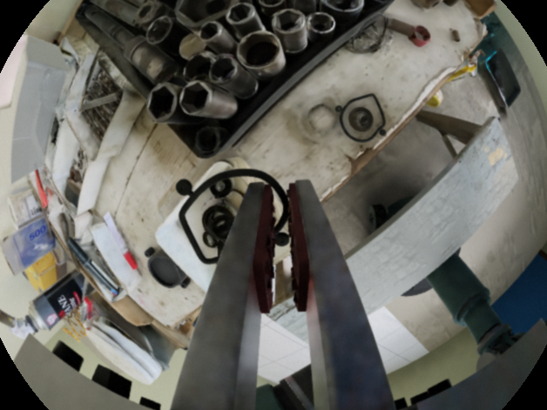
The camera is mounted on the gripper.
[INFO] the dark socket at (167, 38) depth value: 11.9 cm
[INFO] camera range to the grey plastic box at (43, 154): 17.4 cm
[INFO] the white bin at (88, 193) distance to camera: 20.7 cm
